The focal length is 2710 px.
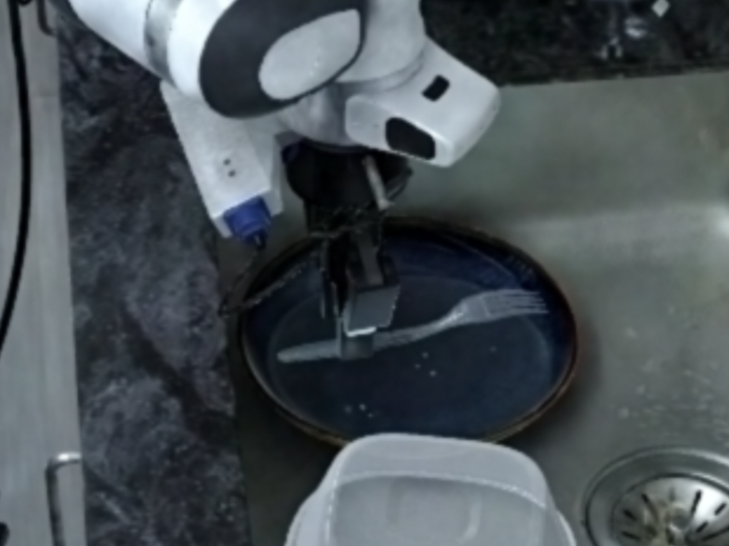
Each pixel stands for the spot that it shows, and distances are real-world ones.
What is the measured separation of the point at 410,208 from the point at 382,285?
20.5 cm

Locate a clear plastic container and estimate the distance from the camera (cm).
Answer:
(398, 525), 155.9 cm

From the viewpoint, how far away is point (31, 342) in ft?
9.37

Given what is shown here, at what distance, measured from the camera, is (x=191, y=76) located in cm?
146.0

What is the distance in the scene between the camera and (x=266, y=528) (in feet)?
5.36

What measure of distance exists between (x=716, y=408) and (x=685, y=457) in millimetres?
46

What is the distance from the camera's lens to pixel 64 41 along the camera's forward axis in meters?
1.77

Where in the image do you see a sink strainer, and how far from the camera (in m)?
(709,525), 1.669 m

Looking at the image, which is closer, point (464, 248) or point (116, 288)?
point (116, 288)

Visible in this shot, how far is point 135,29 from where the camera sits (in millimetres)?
1482

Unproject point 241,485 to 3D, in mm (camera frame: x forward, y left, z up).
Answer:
(1460, 66, -114)

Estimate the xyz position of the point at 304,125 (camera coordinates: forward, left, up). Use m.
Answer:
(1.572, 0.034, 0.085)

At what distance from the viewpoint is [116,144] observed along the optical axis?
1689mm

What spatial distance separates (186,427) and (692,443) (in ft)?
1.20

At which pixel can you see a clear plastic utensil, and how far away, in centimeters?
(464, 309), 174.6 centimeters

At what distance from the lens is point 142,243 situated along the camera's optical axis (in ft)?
5.30

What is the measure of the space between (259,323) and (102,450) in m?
0.28

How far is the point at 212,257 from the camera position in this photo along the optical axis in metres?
1.61
